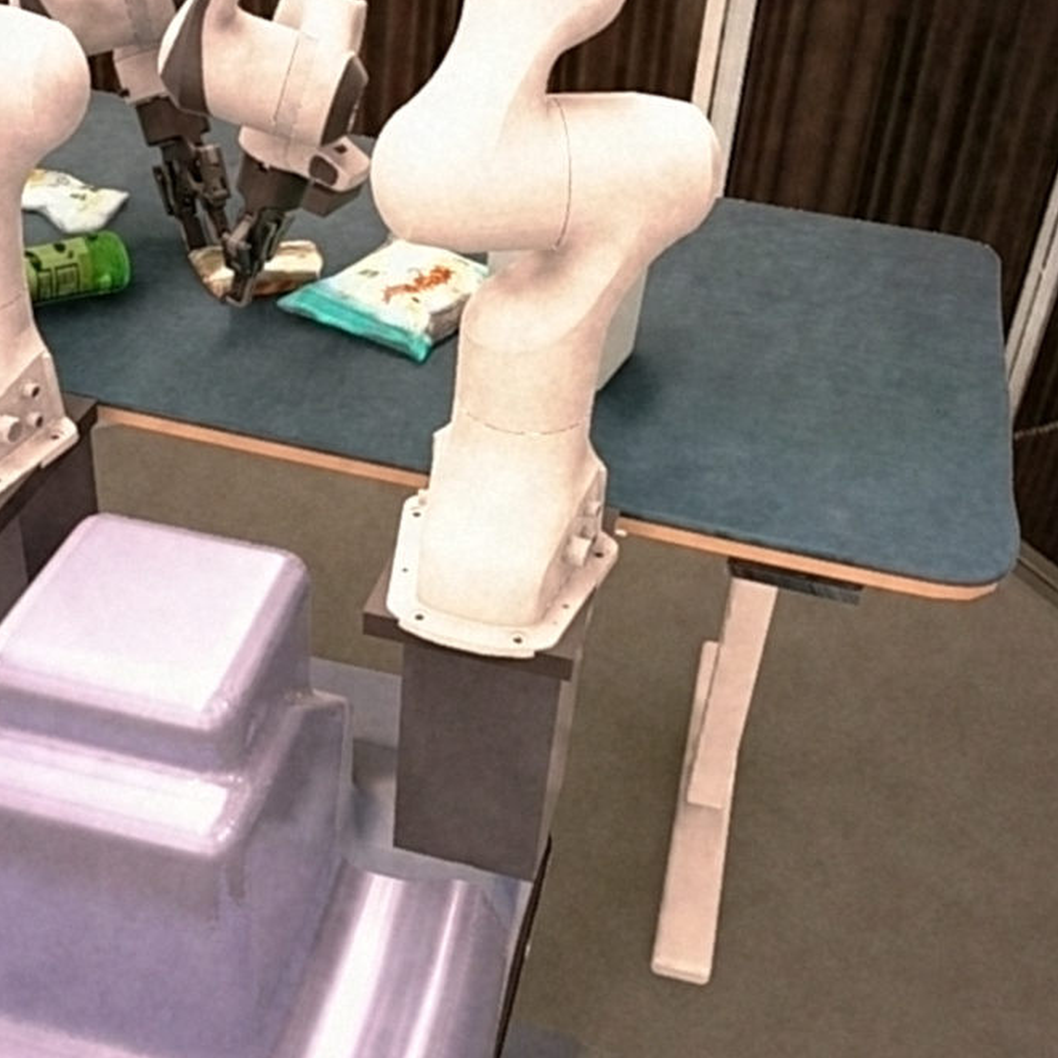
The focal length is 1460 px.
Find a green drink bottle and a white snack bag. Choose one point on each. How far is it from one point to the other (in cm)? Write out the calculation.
Green drink bottle: pixel (85, 265), depth ≈ 153.4 cm
White snack bag: pixel (56, 194), depth ≈ 172.8 cm
Difference in the image plane ≈ 13.8 cm
Depth difference = 172.8 - 153.4 = 19.4 cm
Distance = √(difference in the image plane² + depth difference²) = √(13.8² + 19.4²) = 23.8 cm
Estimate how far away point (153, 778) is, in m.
1.086
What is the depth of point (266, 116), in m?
1.318
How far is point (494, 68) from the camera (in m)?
0.990
